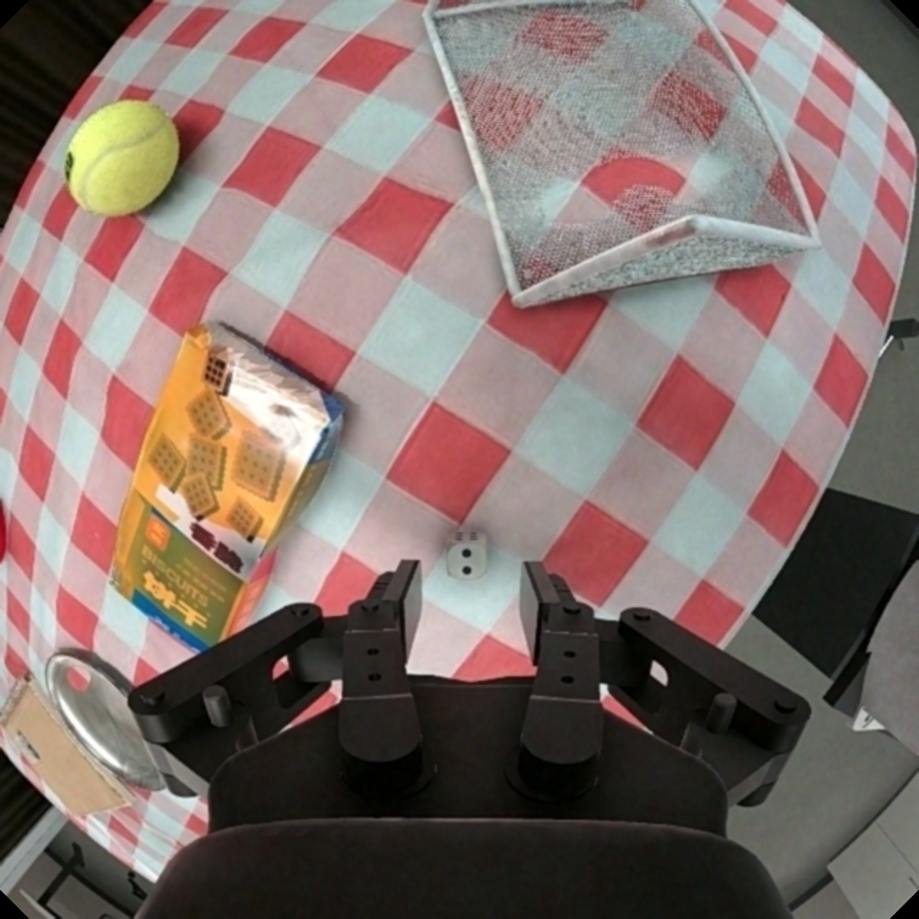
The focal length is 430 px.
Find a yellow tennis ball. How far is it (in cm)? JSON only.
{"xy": [115, 171], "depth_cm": 12.6}
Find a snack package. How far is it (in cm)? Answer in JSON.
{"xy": [250, 430], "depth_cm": 16.7}
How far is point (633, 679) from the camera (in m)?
0.099
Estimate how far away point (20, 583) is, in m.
0.213
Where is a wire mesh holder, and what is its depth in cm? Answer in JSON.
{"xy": [776, 241], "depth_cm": 11.1}
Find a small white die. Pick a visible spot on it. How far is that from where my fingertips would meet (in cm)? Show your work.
Where the fingertips would meet: pixel (470, 591), depth ≈ 14.9 cm
Small white die: pixel (465, 550), depth ≈ 17.7 cm
Ahead = object depth - fingertip depth = 17.7 - 14.9 = 2.8 cm
Right of the fingertips ≈ -0.1 cm
Down from the fingertips ≈ -0.9 cm
Total distance = √(ahead² + right² + down²) = √(2.8² + (-0.1)² + (-0.9)²) = 2.9 cm
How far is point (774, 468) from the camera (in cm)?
18.5
